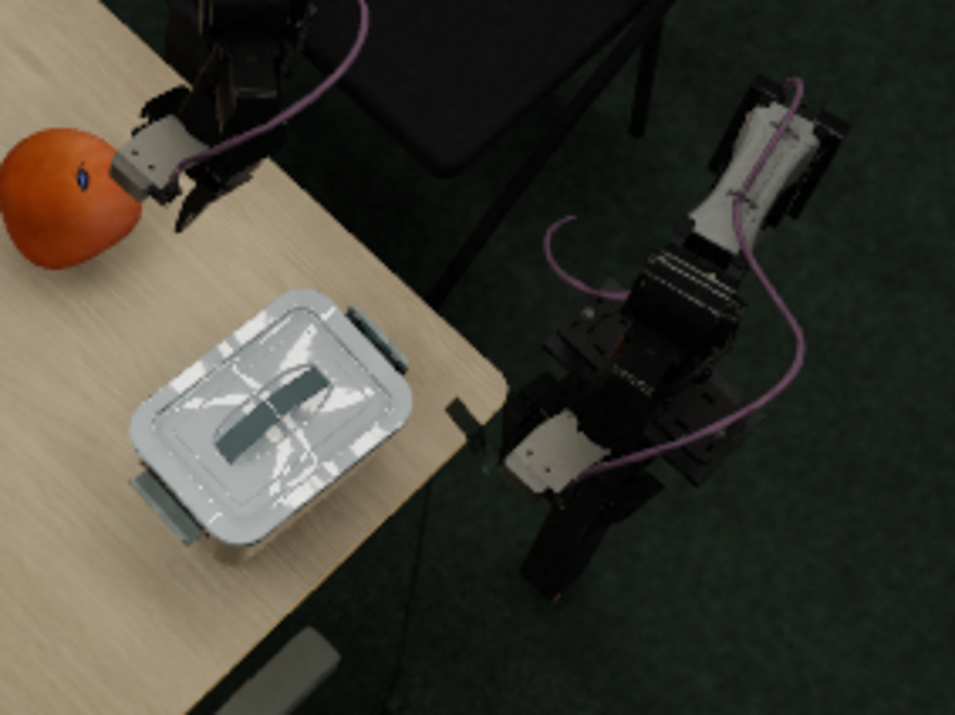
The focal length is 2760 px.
Would you mind estimating how wide the box lid is?
0.17 meters.
Can you estimate how long the box lid is?
0.24 meters.
please estimate depth for the box lid
2.54 meters.
